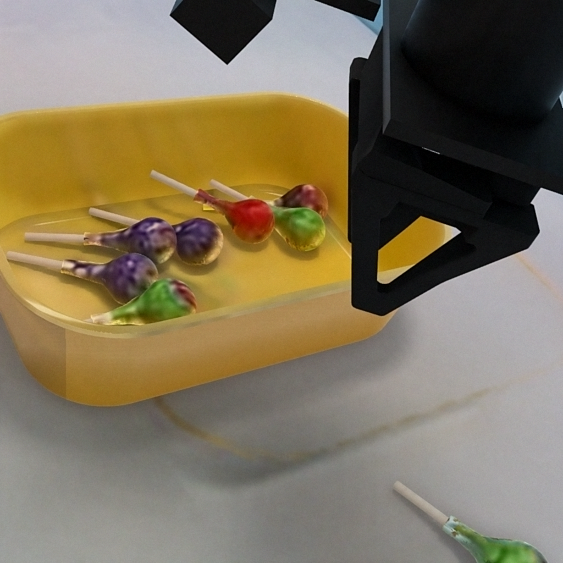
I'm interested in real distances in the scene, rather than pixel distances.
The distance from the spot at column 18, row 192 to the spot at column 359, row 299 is 221 millimetres.
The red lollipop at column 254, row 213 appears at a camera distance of 495 millimetres.
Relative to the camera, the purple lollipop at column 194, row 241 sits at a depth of 469 millimetres.
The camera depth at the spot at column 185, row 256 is 472 millimetres.
